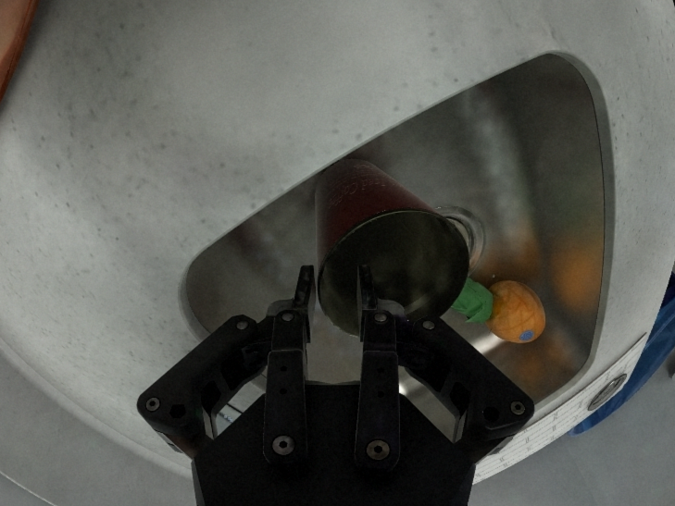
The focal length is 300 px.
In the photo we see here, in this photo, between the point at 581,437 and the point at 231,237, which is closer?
the point at 231,237

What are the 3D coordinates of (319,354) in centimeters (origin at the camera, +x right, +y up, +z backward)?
(-1.9, -10.9, -31.2)

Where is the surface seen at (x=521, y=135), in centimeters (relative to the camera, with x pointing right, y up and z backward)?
(16.7, 10.7, -22.5)

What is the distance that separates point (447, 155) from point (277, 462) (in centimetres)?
28.2

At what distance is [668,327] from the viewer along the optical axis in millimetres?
535

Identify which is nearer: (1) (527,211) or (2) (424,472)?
(2) (424,472)

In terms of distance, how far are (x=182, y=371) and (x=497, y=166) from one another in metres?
0.314

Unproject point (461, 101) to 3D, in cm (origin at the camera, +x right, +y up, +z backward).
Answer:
(11.6, 14.2, -24.2)

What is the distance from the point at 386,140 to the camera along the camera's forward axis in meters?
0.258

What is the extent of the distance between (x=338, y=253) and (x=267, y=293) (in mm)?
88

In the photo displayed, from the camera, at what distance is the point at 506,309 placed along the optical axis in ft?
1.028

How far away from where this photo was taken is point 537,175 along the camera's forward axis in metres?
0.236

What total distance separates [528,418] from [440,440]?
30 mm

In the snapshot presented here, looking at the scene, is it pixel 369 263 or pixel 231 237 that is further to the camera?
pixel 231 237

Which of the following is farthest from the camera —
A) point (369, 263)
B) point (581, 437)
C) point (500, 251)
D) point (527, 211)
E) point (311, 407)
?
point (581, 437)

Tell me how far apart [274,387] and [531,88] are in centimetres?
24.9

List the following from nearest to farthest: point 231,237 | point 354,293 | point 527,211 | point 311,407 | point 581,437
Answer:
point 311,407 < point 354,293 < point 231,237 < point 527,211 < point 581,437

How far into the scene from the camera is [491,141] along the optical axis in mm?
259

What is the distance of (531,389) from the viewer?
31.6 centimetres

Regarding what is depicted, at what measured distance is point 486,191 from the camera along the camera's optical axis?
0.294 m

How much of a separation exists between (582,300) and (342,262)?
0.865 ft

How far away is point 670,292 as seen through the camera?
0.384 metres

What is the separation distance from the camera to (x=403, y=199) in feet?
0.505
